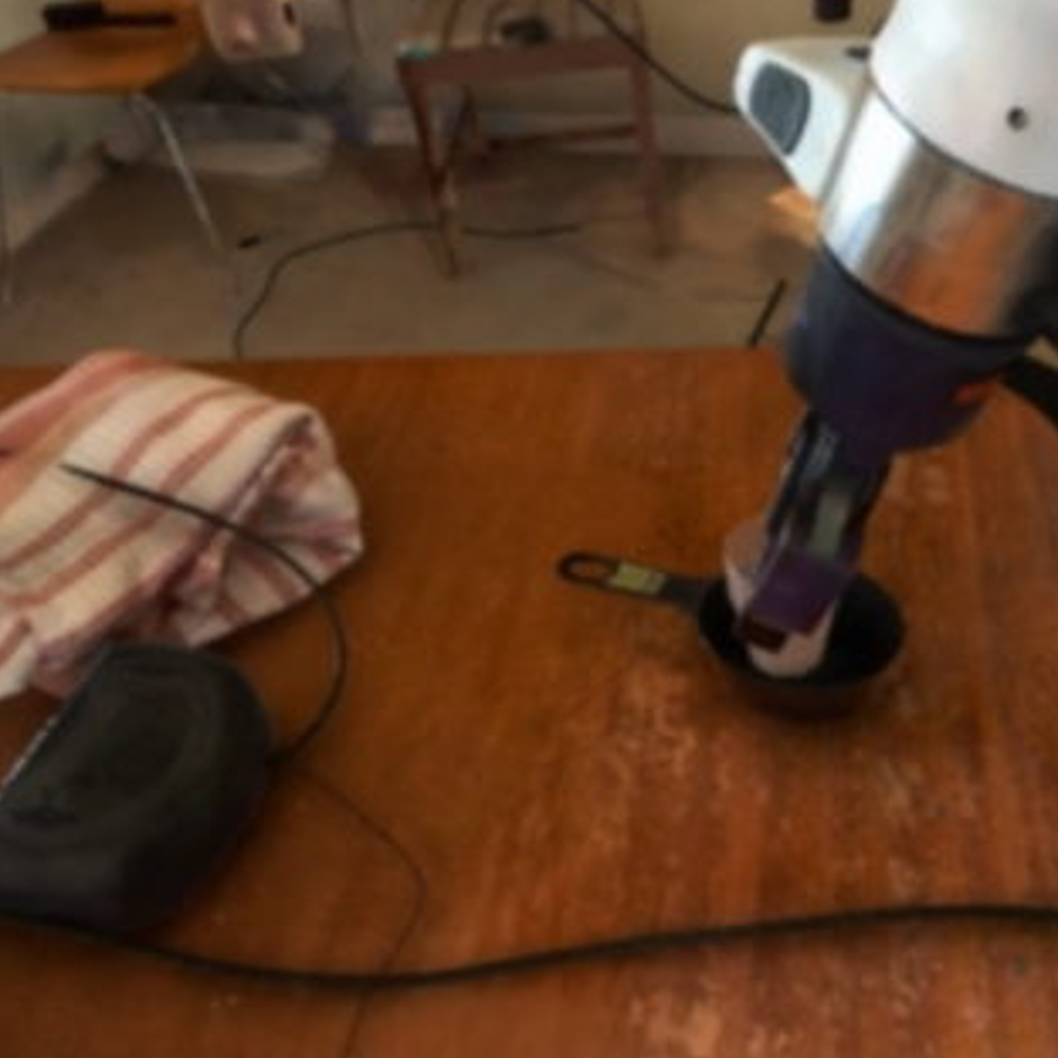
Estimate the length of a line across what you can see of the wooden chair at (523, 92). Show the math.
Real size: about 45.2 cm
Edge pixels: (411, 104), (647, 80)
Size in the image = sqrt((647 - 411)^2 + (104 - 80)^2) = 237 px
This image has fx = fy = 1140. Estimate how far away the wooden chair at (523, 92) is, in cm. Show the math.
Distance = focal length * real size / size in the image = 1140 * 45.2 / 237 = 217.4 cm
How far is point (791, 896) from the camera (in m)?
0.46
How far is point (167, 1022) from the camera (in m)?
0.44
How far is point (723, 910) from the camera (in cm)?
45.5
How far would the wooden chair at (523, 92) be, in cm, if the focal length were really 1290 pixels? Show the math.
Distance = focal length * real size / size in the image = 1290 * 45.2 / 237 = 246.0 cm
